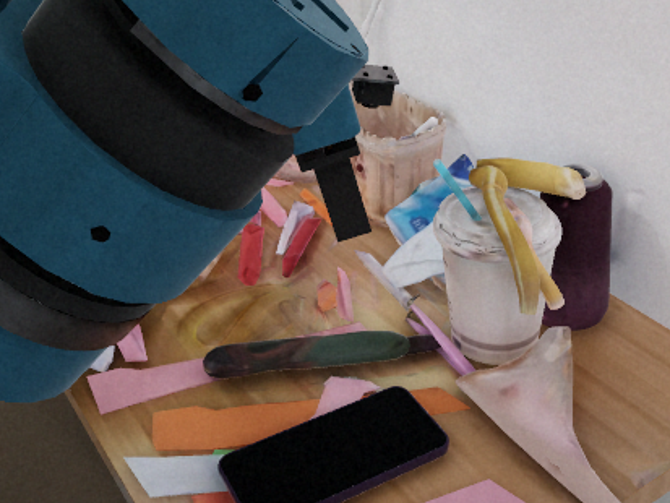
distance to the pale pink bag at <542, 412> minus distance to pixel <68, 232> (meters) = 0.35
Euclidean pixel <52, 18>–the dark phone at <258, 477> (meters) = 0.39
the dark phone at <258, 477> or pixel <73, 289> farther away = dark phone at <258, 477>
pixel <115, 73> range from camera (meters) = 0.20
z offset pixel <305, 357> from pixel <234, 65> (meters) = 0.44
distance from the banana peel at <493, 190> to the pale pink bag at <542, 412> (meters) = 0.15
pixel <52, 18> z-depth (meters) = 0.21
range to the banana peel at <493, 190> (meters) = 0.58
